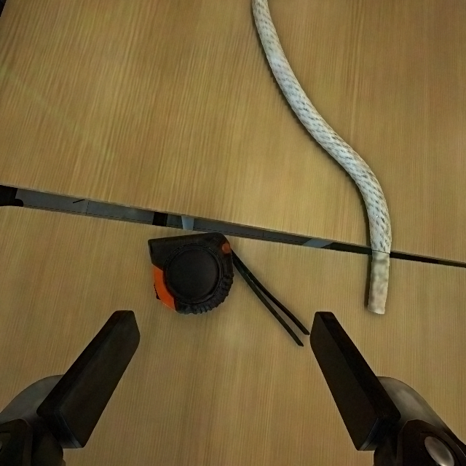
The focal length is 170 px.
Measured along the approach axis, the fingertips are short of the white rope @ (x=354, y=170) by thirteen centimetres.
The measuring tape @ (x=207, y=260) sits six centimetres from the gripper's fingertips.
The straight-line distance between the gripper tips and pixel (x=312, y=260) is fourteen centimetres.
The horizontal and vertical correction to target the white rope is fourteen centimetres right and six centimetres up.
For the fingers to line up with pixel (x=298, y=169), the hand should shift eight centimetres right.
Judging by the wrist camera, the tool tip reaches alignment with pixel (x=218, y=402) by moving down.
